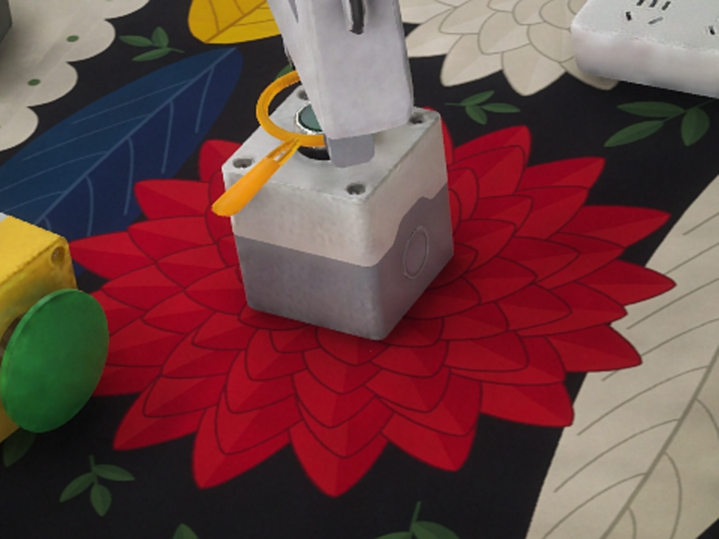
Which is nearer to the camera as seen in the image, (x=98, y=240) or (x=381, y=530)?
(x=381, y=530)

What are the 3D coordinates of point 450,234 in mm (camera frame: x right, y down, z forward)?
(39, -15, 1244)

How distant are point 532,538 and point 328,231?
16.4 cm

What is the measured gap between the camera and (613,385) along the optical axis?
1.172 m

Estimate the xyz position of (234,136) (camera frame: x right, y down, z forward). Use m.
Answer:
(-0.058, -0.062, 1.349)

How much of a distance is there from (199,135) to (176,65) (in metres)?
0.065

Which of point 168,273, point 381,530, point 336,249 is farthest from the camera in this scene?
point 168,273

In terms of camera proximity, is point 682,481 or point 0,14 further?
point 0,14

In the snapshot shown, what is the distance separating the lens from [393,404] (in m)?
1.178

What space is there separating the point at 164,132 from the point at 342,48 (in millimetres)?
308

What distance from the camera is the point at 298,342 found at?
121.9 cm

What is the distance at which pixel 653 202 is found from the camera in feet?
4.169

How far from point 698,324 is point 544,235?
94 millimetres

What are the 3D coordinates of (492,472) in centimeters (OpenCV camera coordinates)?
(5.2, 8.0, 113.8)

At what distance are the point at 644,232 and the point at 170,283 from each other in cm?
20.8

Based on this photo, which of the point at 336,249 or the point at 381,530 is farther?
the point at 336,249

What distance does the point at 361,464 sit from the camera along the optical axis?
1.150 metres

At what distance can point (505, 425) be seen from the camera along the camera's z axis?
3.806ft

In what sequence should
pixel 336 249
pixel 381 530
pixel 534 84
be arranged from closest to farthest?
pixel 381 530
pixel 336 249
pixel 534 84

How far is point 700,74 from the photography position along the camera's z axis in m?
1.320

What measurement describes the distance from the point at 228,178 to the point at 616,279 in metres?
0.172

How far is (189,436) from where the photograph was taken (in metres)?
1.177

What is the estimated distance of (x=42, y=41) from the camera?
1436 mm
